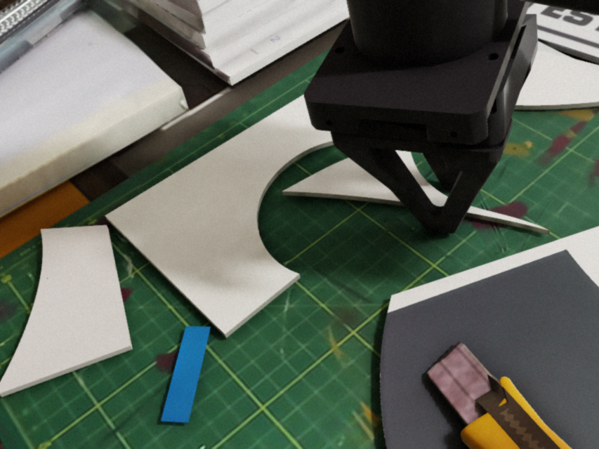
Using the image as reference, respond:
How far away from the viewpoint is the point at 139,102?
40.0 centimetres

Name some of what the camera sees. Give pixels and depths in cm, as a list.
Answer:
- clear pen [36,31]: 44.3 cm
- blue strip [178,413]: 28.2 cm
- large white offcut [172,219]: 35.0 cm
- yellow utility knife [496,426]: 24.9 cm

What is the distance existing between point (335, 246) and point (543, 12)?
0.690 ft

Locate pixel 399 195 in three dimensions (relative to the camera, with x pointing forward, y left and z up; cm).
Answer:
(31.0, -4.4, 1.3)

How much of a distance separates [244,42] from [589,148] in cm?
20.5

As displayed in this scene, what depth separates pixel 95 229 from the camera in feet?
1.155

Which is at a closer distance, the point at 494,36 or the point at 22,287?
the point at 494,36

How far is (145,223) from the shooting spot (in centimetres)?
35.1

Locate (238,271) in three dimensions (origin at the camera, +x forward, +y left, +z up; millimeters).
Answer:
(323, 28, -22)

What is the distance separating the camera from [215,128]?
0.399 m

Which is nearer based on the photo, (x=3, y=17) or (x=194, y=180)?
(x=194, y=180)

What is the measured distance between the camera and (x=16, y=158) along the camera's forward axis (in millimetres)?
380

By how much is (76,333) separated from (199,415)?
7.2cm

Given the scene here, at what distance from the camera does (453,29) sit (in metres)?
0.235

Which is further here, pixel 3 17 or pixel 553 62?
pixel 3 17

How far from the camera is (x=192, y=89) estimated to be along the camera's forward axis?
43.1 cm

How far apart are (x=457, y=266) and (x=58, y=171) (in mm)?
220

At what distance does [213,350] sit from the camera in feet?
0.991
